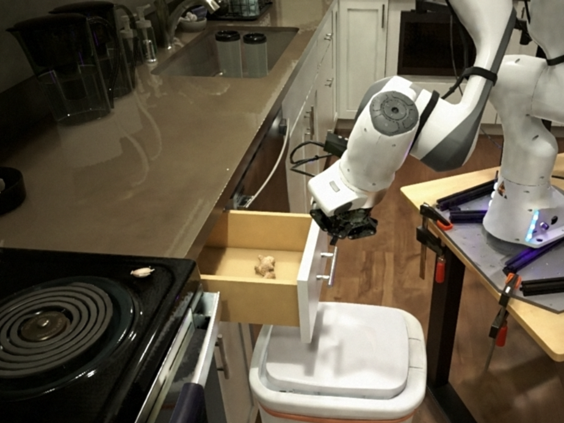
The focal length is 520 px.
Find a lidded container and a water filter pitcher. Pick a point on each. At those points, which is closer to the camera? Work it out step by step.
Lidded container: at (254, 49), depth ≈ 204.9 cm
Water filter pitcher: at (66, 58), depth ≈ 130.3 cm
Depths: 130.3 < 204.9
Answer: water filter pitcher
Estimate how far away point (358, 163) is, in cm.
74.5
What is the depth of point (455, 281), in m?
1.431
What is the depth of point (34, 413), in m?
0.647
